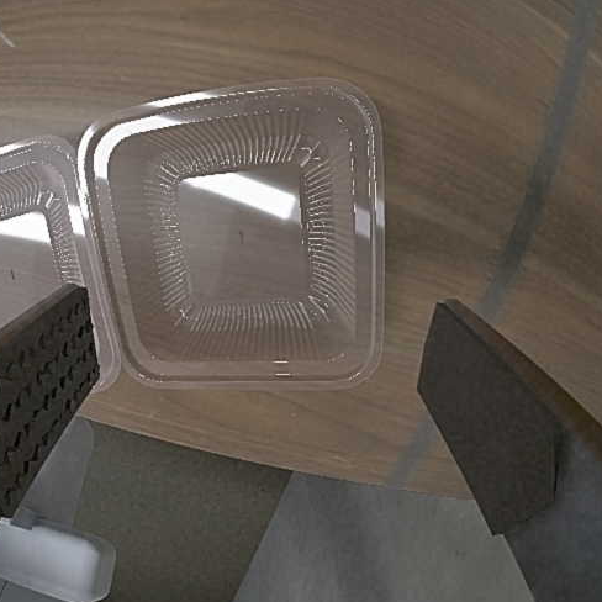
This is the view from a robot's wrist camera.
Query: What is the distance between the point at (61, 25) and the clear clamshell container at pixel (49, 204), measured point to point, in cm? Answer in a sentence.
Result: A straight line from the point at (61, 25) to the clear clamshell container at pixel (49, 204) would be 12.1 cm long.
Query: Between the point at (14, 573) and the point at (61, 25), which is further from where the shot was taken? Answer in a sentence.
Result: Between the point at (61, 25) and the point at (14, 573), the greater distance from the camera belongs to the point at (14, 573).
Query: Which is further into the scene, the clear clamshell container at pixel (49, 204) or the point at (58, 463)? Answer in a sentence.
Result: From the camera's viewpoint, the farther of the clear clamshell container at pixel (49, 204) and the point at (58, 463) is the point at (58, 463).
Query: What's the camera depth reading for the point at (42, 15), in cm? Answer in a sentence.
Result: In camera coordinates, the point at (42, 15) has a depth of 17.1 cm.
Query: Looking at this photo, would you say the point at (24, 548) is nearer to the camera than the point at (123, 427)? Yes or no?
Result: no
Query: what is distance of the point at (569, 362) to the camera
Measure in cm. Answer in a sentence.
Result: Looking through the camera, the point at (569, 362) is about 28.2 cm away.
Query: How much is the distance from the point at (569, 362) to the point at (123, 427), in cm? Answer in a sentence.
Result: The vector from the point at (569, 362) to the point at (123, 427) has a length of 37.0 cm.
